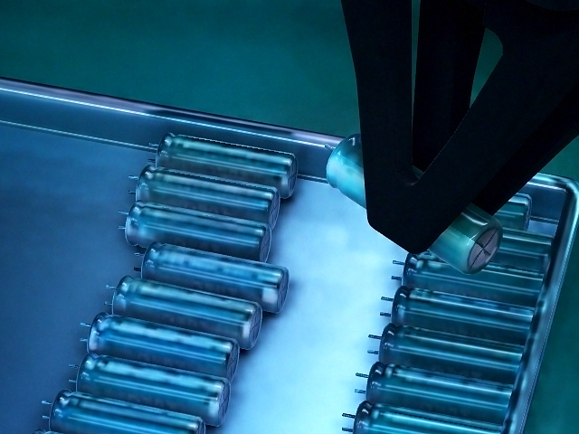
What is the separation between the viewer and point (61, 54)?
2.489 feet

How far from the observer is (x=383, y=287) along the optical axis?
686mm

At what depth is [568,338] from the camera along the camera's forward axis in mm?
672

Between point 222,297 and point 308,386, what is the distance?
35 millimetres

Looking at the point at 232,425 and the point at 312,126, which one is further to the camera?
the point at 312,126

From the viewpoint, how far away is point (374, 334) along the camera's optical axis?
67.4 cm

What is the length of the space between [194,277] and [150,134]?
0.065 m

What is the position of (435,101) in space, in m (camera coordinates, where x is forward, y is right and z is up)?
(0.515, 0.032, 0.025)

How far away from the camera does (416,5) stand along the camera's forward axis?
0.767 meters

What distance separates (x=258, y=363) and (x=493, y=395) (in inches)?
2.77

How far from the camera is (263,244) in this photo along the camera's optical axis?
0.685 meters

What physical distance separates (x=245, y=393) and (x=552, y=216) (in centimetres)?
10.8

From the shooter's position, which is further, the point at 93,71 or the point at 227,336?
the point at 93,71

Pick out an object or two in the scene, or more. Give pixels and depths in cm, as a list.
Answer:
- capacitor (484, 239): 50.2 cm

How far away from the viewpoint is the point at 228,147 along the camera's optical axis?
0.705 m

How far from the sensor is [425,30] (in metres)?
0.515

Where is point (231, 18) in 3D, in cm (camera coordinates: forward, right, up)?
(76.6, -1.9, 6.4)
